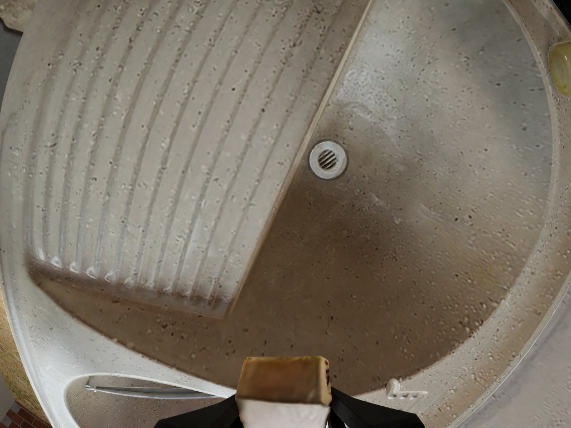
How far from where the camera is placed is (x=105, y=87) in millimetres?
159

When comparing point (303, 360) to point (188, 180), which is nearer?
point (303, 360)

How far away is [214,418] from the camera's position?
78mm

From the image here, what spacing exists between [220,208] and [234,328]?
14.8 cm

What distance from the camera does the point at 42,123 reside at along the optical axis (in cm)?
14.7

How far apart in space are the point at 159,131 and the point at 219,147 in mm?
53

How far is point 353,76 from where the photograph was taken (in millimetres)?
330

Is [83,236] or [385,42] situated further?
[385,42]

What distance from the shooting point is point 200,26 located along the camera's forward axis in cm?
16.9

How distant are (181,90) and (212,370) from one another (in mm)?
258

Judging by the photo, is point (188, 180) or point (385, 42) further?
point (385, 42)

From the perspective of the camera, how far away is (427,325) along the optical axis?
0.275 metres

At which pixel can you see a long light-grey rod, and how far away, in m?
[181, 394], 0.395 m

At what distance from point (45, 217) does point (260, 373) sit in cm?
23.1

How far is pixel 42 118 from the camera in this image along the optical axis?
14.5 cm

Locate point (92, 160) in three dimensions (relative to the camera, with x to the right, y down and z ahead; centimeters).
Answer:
(-16.1, -4.4, 17.7)

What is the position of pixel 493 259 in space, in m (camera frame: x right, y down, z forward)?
(0.254, 0.056, 0.251)

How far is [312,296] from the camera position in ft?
1.159
